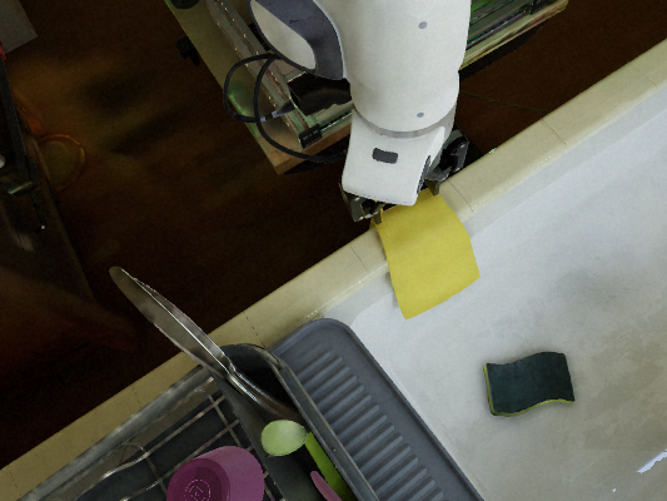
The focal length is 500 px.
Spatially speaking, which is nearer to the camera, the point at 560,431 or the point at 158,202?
the point at 560,431

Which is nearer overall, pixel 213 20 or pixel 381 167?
pixel 381 167

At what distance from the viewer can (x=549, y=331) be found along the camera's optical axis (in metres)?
0.747

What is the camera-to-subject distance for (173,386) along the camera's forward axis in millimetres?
482

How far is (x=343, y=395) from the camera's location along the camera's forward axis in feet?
1.781

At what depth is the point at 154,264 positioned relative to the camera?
169.5cm

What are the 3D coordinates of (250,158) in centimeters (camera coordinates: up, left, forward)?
(32.8, 29.4, 179.8)

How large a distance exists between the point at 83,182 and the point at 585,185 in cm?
170.5

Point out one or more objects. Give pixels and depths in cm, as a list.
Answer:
- table knife [177,337]: 43.2 cm
- green spoon [284,437]: 42.7 cm
- yellow glove [441,268]: 63.9 cm
- dish drying rack [154,411]: 51.1 cm

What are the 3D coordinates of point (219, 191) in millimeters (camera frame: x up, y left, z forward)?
(208, 398, 1766)

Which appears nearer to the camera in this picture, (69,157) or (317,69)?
(317,69)

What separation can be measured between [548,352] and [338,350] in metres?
0.343

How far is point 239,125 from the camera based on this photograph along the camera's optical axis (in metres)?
1.855

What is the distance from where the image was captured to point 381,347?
0.716 metres

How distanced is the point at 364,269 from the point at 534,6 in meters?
0.584

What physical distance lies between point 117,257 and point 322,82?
1454 millimetres

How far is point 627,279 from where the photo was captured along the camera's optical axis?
29.99 inches

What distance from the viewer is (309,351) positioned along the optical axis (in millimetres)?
565
